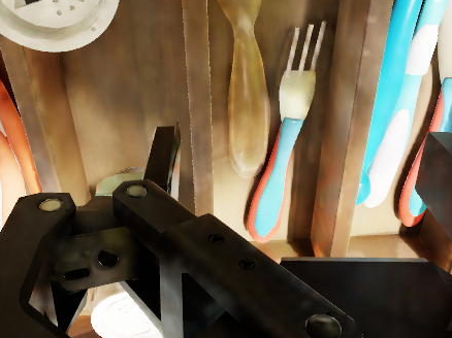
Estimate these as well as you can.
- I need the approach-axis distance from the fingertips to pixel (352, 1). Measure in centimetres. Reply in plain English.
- 6.4 cm ahead.
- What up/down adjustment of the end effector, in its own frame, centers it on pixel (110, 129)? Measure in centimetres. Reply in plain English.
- The gripper should go 3.6 cm down.
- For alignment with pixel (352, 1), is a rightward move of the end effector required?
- Yes.
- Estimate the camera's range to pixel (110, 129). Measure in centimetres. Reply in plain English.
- 27.2 cm.
